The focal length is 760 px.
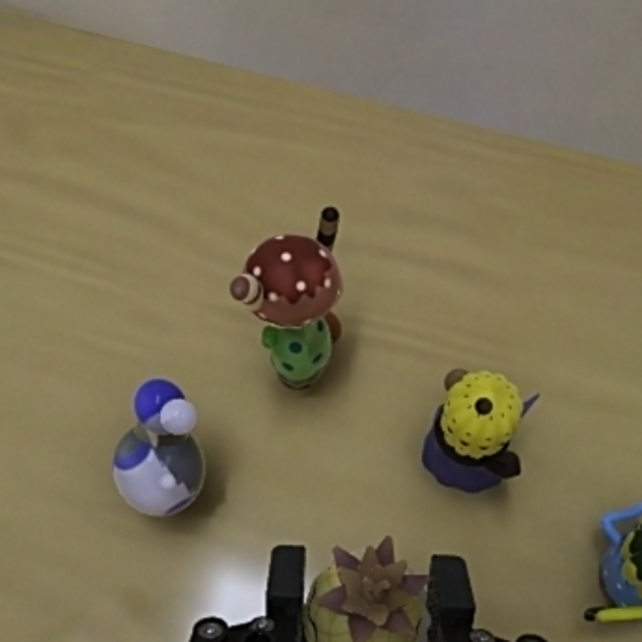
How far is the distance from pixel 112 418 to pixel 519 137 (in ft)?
0.669

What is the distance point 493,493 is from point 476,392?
0.054 meters

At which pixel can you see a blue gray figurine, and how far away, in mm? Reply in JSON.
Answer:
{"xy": [174, 482], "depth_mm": 214}

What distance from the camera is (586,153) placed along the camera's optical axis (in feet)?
1.079

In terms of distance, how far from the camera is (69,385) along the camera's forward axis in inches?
10.65

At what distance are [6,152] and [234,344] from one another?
0.131 m

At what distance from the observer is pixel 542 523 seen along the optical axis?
245mm

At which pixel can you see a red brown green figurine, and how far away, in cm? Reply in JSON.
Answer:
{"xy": [286, 290], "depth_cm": 21.1}

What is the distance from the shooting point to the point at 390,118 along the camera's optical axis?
13.29 inches

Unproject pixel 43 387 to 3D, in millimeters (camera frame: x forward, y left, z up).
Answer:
(270, 98, -25)

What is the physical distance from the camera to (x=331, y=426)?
10.36 inches

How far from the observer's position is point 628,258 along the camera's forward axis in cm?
30.1

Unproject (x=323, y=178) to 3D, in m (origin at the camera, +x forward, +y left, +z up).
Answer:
(0.320, -0.002, 0.056)

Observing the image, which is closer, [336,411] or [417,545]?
[417,545]

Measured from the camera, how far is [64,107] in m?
0.339

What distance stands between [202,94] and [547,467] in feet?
0.700

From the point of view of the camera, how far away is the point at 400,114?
1.112 feet

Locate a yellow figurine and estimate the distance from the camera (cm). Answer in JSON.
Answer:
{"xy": [366, 620], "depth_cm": 14.3}
